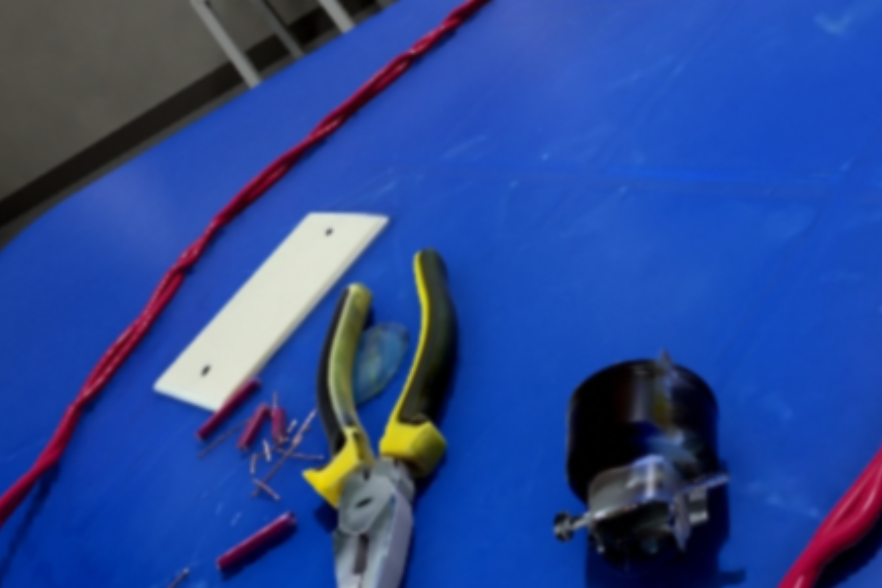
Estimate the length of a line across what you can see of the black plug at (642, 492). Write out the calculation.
Actual size ~ 4.9 cm
Edge pixels: (633, 577), (657, 361)
Size in the image = sqrt((657 - 633)**2 + (577 - 361)**2) = 217 px
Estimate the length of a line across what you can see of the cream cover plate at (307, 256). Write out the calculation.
Actual size ~ 11.3 cm
Edge pixels: (185, 403), (357, 212)
Size in the image = sqrt((357 - 185)**2 + (403 - 212)**2) = 257 px
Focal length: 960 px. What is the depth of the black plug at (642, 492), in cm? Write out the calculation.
Distance from the camera = focal length * actual size / size in the image = 960 * 4.9 / 217 = 21.7 cm
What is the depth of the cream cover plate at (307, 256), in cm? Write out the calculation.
Distance from the camera = focal length * actual size / size in the image = 960 * 11.3 / 257 = 42.2 cm
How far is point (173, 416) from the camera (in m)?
0.400
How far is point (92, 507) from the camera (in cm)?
38.1
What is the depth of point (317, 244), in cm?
43.7
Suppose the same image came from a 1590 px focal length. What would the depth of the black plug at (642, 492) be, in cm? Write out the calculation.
Distance from the camera = focal length * actual size / size in the image = 1590 * 4.9 / 217 = 35.9 cm
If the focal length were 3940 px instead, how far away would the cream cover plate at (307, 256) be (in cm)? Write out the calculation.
Distance from the camera = focal length * actual size / size in the image = 3940 * 11.3 / 257 = 173.2 cm
